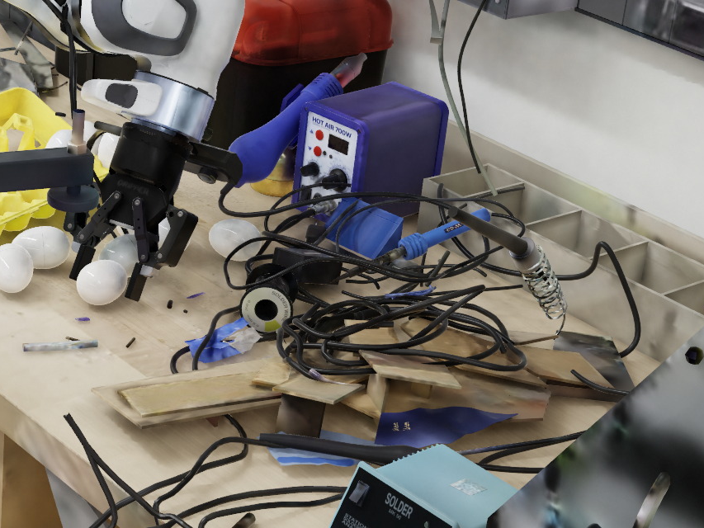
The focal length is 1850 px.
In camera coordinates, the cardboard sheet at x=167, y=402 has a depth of 5.4 ft.
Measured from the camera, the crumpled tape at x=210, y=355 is 5.9 ft away.
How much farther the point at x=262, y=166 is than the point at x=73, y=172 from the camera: 2.9 ft.
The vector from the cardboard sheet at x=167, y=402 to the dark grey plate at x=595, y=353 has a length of 1.6 ft.
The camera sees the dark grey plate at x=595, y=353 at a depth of 6.2 ft.
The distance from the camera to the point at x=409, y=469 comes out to 4.9 ft.
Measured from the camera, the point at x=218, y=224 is 6.6 ft away.
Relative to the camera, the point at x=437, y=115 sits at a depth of 7.1 ft.
